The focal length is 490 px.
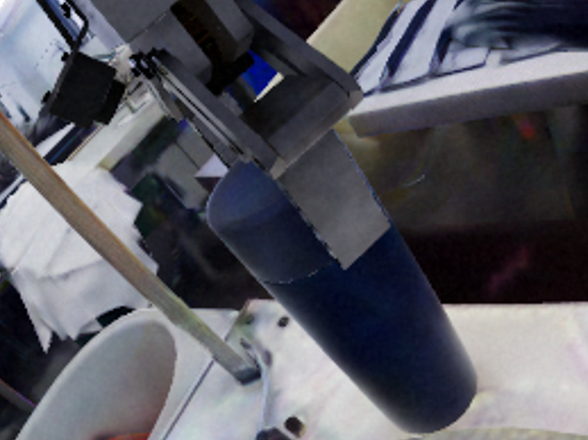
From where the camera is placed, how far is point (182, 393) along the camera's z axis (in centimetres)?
43.3

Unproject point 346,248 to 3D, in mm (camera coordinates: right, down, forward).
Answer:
(18, 10, 171)

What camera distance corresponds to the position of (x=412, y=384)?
0.786 feet

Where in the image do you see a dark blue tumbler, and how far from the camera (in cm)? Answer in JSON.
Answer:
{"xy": [409, 354], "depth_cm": 22.8}

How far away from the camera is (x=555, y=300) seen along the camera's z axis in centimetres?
48.9

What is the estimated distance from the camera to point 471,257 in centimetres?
62.7

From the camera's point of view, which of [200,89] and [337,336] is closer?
[200,89]

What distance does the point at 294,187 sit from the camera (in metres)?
0.151

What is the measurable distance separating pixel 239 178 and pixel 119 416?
590 millimetres

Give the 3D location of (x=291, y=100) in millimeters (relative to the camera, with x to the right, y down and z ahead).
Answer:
(0, -31, 126)

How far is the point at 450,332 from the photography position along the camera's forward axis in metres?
0.252

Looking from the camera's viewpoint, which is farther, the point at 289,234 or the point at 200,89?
the point at 289,234

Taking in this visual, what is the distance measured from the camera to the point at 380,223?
0.174 meters

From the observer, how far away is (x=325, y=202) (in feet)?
0.521

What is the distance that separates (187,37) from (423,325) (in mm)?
170

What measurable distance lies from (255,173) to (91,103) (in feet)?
0.253
